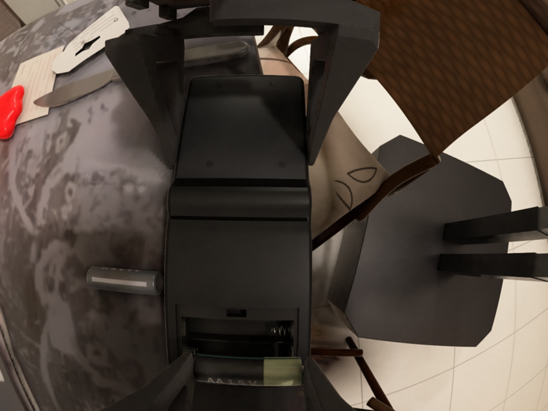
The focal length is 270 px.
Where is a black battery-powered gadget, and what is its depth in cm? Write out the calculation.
Location: (245, 240)
Endpoints: (167, 220), (311, 220)
Size in pixels = 311 − 167 = 144 px
Actual size ≈ 7.4 cm
Depth = focal length × actual size ÷ size in pixels = 270 × 7.4 ÷ 144 = 13.9 cm
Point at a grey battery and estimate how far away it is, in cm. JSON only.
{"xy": [116, 275], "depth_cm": 13.1}
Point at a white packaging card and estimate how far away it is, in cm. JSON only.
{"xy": [105, 28], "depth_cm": 16.7}
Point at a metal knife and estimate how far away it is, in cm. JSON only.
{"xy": [54, 100], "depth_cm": 15.9}
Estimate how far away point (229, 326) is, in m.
0.135
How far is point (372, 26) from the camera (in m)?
0.086
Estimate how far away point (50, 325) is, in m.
0.135
